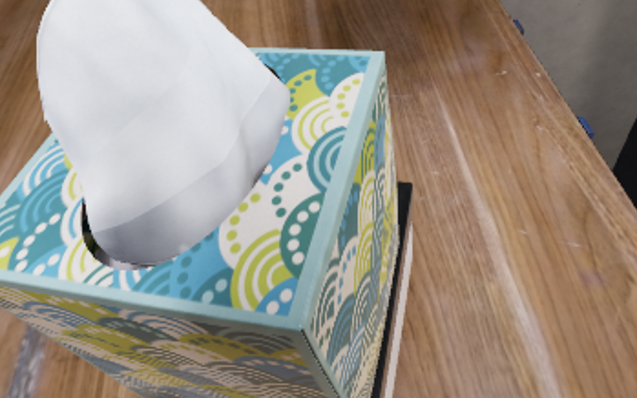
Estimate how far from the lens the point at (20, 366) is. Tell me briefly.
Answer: About 36.0 cm from the camera.
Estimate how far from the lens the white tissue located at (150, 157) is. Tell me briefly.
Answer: About 13.1 cm from the camera.
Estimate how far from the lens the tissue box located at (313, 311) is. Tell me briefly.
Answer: About 11.8 cm from the camera.
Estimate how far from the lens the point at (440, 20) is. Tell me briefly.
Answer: About 55.6 cm from the camera.
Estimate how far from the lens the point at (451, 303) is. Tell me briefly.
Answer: About 33.2 cm from the camera.
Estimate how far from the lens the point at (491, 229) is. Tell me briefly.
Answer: About 36.6 cm from the camera.
